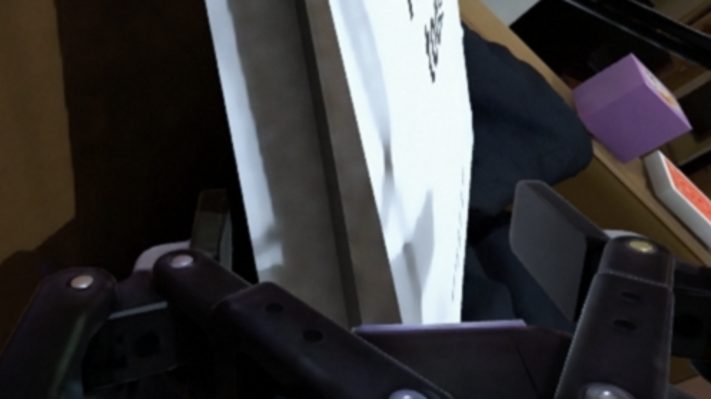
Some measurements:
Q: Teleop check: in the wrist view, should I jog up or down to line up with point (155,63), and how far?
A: up by 1.5 inches
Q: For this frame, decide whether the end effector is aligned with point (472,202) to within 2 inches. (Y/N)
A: N
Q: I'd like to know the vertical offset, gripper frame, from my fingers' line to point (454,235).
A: down by 1.6 inches
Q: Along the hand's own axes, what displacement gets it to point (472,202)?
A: right by 4.1 inches / down by 3.1 inches / forward by 6.7 inches
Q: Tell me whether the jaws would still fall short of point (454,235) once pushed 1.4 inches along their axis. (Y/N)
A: Y
